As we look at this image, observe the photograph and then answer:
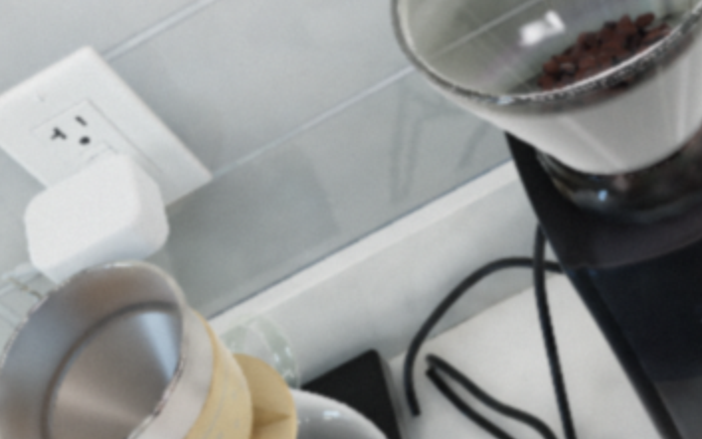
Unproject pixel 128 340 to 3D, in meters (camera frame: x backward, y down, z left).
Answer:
(-0.667, 0.062, 0.113)

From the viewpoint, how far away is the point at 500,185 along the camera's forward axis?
74.1 cm

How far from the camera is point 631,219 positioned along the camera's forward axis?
1.800 ft

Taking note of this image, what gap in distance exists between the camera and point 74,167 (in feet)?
2.174

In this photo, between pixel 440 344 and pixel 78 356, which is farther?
pixel 440 344

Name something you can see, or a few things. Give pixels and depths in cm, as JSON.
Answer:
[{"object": "silver metal container", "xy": [86, 398], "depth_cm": 66.3}]

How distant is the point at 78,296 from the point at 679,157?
306mm

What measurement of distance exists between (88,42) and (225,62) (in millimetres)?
68

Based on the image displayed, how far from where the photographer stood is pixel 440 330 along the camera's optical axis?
830mm

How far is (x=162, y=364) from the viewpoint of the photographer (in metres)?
0.669

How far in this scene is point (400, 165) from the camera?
727 millimetres

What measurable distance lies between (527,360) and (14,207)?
1.042ft

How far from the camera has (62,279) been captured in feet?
2.121

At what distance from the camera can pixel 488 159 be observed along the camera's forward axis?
2.433 ft

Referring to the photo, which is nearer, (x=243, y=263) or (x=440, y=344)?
(x=243, y=263)

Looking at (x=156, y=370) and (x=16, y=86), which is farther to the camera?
(x=156, y=370)

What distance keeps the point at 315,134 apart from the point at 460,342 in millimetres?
199

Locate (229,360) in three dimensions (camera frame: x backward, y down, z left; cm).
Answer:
(-63.8, 6.9, 5.9)
